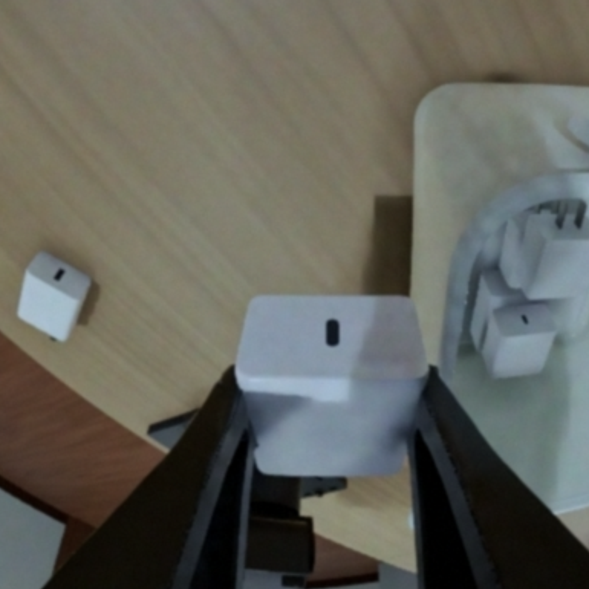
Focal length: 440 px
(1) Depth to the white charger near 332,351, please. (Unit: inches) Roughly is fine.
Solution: Roughly 4 in from the viewpoint.
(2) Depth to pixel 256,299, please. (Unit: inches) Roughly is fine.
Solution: Roughly 4 in from the viewpoint.
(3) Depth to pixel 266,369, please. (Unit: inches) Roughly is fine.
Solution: Roughly 3 in from the viewpoint.
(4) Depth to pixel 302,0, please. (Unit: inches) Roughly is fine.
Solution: Roughly 7 in from the viewpoint.
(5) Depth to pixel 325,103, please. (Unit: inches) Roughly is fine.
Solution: Roughly 9 in from the viewpoint.
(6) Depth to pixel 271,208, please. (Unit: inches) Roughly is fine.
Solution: Roughly 10 in from the viewpoint.
